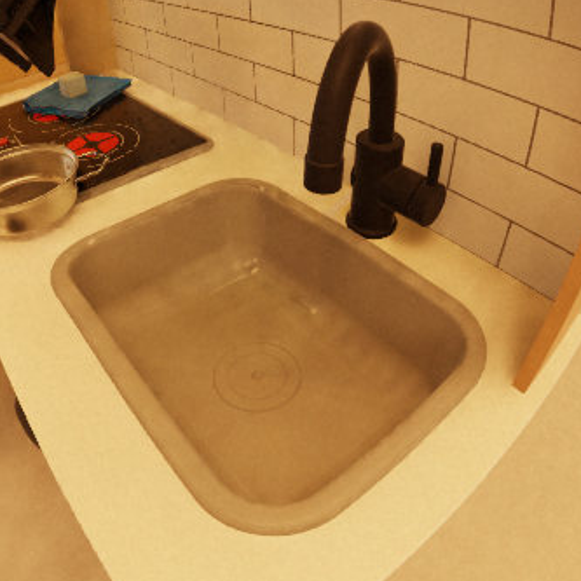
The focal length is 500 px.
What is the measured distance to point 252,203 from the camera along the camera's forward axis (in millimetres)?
385

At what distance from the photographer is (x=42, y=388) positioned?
239 millimetres

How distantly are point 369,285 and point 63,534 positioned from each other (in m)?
0.78

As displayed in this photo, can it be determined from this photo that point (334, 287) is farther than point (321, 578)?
Yes

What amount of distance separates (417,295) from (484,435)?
0.10 meters

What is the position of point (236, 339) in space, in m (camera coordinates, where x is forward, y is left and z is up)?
(0.358, 0.037, -0.035)

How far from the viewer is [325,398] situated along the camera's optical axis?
0.33 metres

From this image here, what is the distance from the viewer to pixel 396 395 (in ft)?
1.07

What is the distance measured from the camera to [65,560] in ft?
2.46

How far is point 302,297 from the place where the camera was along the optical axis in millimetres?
381

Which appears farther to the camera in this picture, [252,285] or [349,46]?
[252,285]

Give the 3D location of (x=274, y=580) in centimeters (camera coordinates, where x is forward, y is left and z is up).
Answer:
(18.2, -0.1, -11.6)

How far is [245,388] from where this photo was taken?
328 millimetres

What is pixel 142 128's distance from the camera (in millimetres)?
453

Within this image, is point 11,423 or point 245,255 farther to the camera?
point 11,423

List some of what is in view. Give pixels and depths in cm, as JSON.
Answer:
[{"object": "metal pot", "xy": [23, 196], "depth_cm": 35.9}, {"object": "blue cloth", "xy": [116, 86], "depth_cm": 51.8}]

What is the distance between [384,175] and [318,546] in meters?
0.21

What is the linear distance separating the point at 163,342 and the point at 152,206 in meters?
0.10
